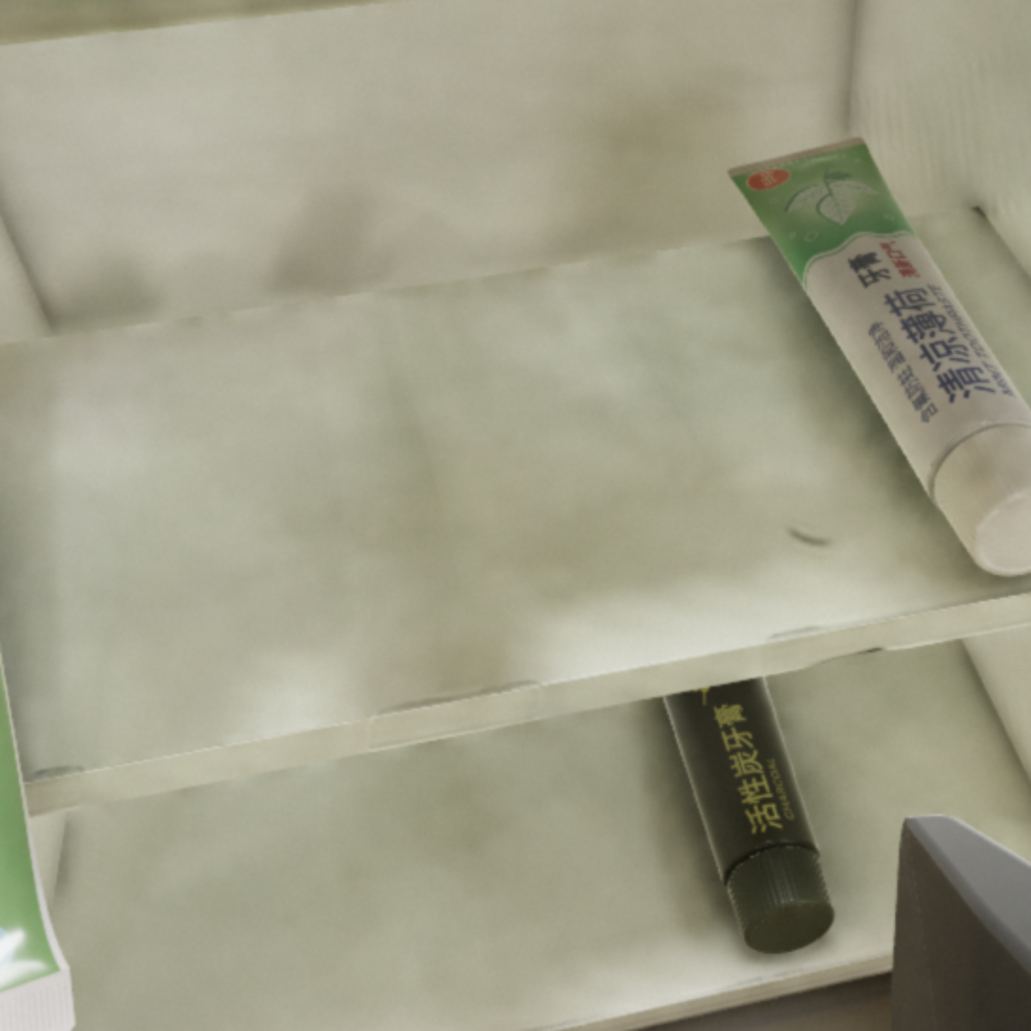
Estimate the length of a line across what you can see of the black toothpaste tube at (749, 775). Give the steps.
Actual size ≈ 3.1 cm
Edges: (693, 793), (791, 763)
Size in pixels = √((791 - 693)² + (793 - 763)²) = 102 px
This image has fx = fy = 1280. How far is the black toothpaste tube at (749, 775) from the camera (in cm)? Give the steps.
Distance from the camera = focal length · actual size / size in pixels = 1280 · 3.1 / 102 = 38.9 cm
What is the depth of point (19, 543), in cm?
28.1
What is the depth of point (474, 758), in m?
0.42
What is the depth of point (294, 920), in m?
0.38
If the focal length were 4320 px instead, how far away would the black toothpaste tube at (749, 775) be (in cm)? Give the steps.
Distance from the camera = focal length · actual size / size in pixels = 4320 · 3.1 / 102 = 131.3 cm
